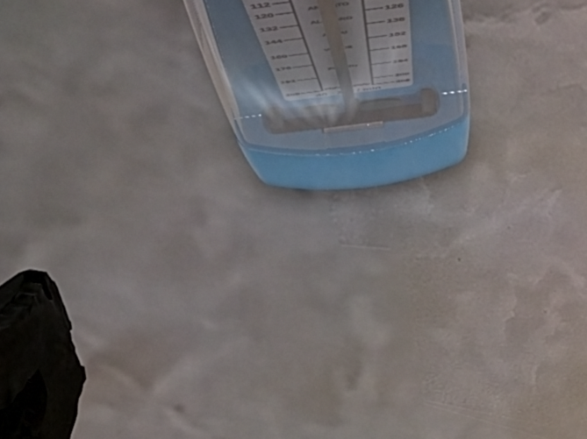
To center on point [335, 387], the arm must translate left.
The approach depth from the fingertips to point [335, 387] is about 92 mm.
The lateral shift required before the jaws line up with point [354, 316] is 12 mm left.
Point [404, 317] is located 189 mm from the end effector's fingertips.
